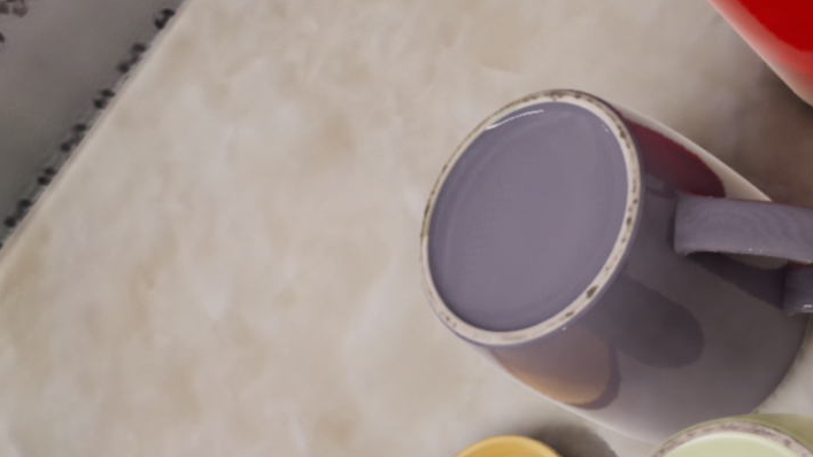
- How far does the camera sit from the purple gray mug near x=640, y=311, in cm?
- 33.0cm
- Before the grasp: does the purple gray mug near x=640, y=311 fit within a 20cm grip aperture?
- yes
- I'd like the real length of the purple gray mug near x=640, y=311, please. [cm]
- 11.5cm
